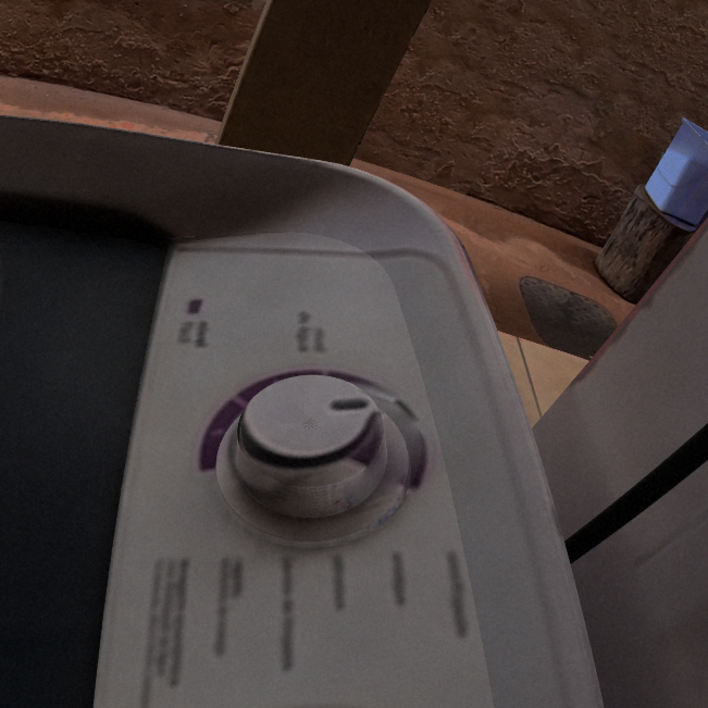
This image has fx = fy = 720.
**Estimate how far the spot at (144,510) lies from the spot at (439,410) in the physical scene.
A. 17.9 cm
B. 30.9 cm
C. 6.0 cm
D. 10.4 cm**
D

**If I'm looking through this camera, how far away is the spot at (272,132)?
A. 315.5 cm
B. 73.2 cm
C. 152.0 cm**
C

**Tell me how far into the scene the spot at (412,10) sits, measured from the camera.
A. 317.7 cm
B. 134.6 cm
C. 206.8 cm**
B

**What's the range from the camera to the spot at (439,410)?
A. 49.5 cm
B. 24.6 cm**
B

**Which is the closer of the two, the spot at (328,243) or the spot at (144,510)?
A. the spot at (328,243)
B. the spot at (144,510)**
B

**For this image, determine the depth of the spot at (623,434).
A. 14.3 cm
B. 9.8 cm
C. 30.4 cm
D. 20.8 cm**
C

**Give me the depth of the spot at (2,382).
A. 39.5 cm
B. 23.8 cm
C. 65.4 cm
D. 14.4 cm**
B

